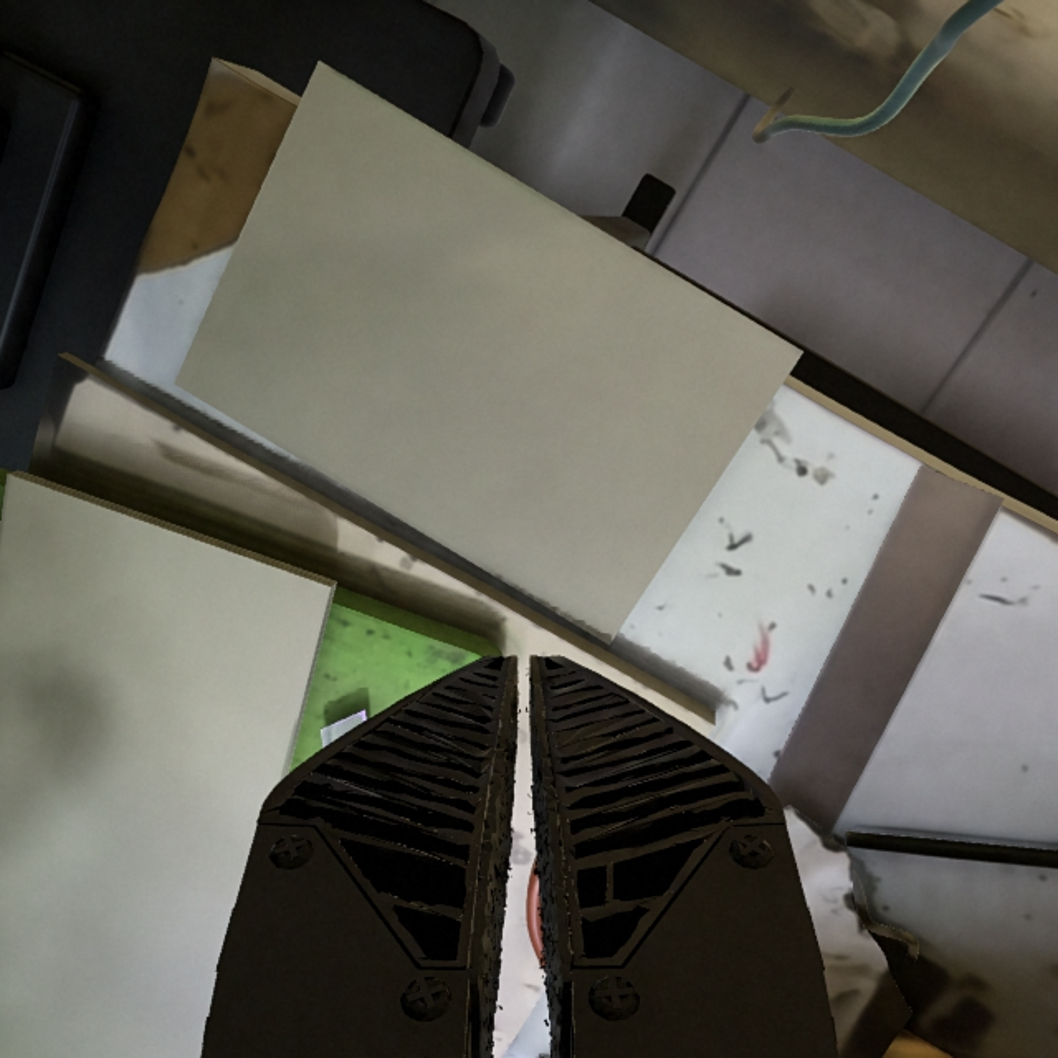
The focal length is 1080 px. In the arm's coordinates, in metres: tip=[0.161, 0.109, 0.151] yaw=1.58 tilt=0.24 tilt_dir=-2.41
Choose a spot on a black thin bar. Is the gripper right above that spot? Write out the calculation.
Black thin bar: at (895, 840)
Going straight down, the gripper lands at: (629, 419)
Gap right in the picture ~ 0.105 m
Gap up in the picture ~ -0.157 m
Picture right, in the arm's axes = (cos(yaw), sin(yaw)) = (cos(1.58), sin(1.58)) = (-0.009, 1.000)
Picture up, in the arm's axes = (-sin(yaw), cos(yaw)) = (-1.000, -0.009)
Move = gap right * picture right + gap up * picture up = 0.105 * (-0.009, 1.000) + (-0.157) * (-1.000, -0.009) = (0.156, 0.106) m
Target = tip + move = (0.161, 0.109) + (0.156, 0.106) = (0.317, 0.215) m
Length of the move = sqrt(0.156**2 + 0.106**2) = 0.189 m
Lined up (within 0.02 m)? 0.189 >= 0.02, so no
